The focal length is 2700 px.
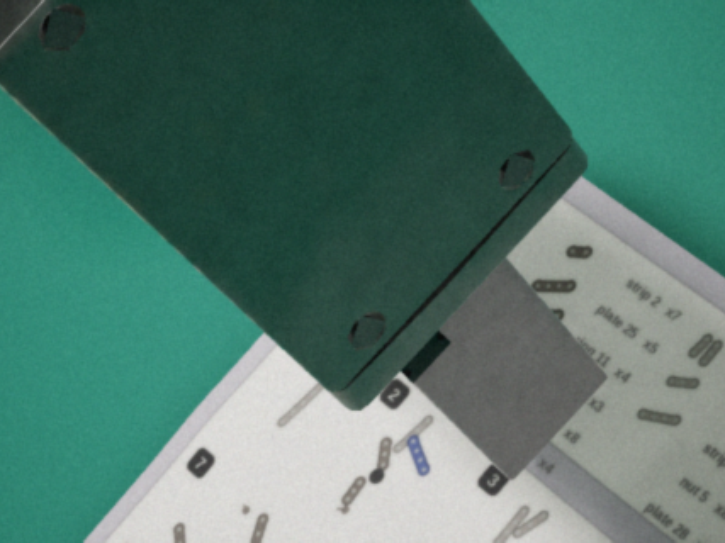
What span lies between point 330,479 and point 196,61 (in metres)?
0.249

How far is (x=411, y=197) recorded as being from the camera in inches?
12.53

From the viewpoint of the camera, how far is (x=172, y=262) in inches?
22.82

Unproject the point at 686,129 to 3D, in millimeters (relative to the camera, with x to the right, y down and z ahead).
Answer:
(64, -28, 531)

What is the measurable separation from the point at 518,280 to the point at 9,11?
0.515 ft

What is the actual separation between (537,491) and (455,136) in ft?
0.644

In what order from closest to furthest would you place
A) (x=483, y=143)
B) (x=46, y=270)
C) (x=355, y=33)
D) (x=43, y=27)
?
(x=43, y=27) → (x=355, y=33) → (x=483, y=143) → (x=46, y=270)

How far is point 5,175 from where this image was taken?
61.7cm

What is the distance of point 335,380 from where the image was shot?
32.7 cm

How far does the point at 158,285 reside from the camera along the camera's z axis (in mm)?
578

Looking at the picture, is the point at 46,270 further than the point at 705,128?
Yes

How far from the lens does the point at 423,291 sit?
0.328m

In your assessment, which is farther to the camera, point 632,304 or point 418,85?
point 632,304

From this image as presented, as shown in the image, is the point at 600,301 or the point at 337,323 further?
the point at 600,301

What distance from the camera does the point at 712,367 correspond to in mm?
499

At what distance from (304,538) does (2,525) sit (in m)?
0.078

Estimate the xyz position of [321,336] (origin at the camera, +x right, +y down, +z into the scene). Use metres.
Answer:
(-0.005, 0.008, 0.322)

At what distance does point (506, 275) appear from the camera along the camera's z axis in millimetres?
413

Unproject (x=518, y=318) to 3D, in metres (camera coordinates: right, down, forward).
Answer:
(0.024, 0.007, 0.421)

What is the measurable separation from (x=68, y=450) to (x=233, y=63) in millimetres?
288

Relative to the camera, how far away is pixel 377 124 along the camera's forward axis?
1.013 feet

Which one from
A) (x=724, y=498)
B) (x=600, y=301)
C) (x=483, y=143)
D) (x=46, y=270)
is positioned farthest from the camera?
(x=46, y=270)

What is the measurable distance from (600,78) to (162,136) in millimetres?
268
